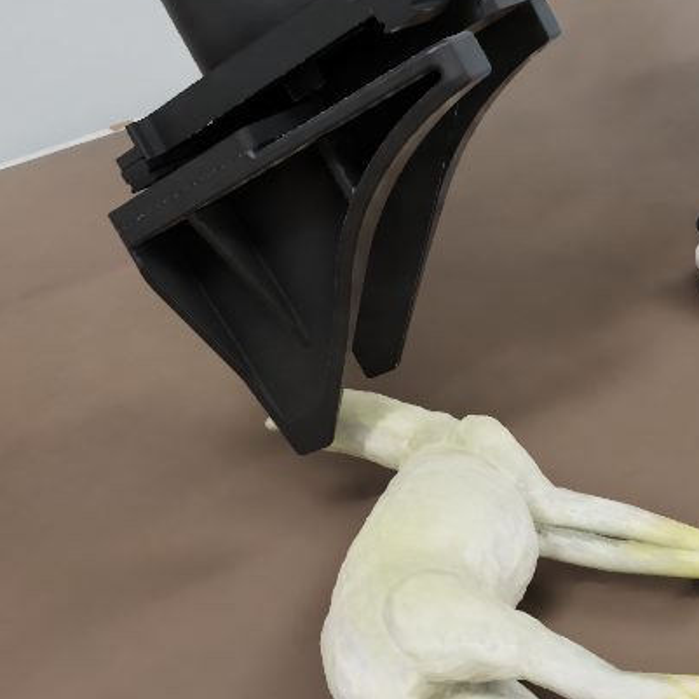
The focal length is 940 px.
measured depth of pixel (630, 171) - 18.3in
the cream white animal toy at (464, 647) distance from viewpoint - 8.0in
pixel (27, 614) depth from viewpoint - 10.7in
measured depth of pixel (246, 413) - 13.4in
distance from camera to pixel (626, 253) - 15.8in
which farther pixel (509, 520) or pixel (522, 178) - pixel (522, 178)
